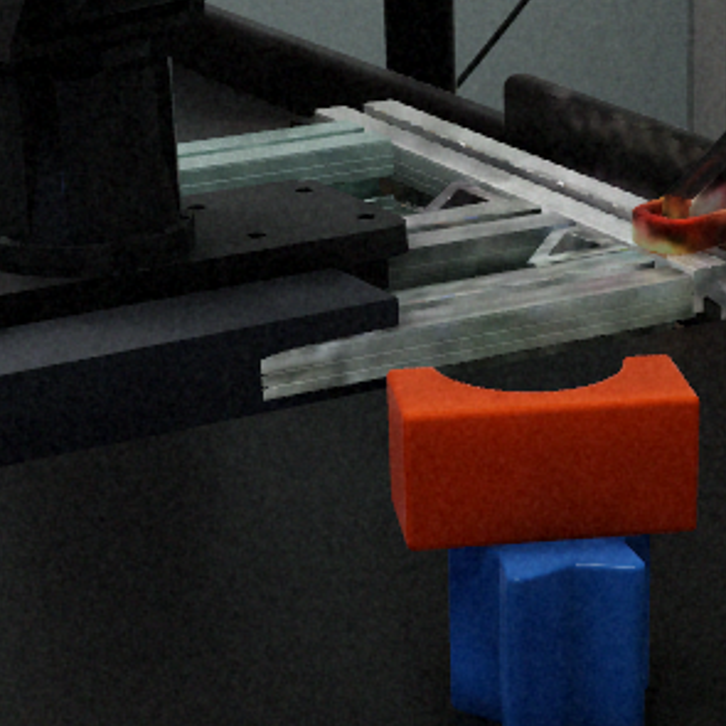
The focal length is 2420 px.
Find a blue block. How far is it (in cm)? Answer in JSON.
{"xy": [532, 643], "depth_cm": 48.8}
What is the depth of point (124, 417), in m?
0.701
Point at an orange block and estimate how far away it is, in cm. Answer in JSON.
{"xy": [601, 476], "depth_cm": 49.1}
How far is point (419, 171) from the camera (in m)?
0.940
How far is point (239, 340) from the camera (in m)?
0.715
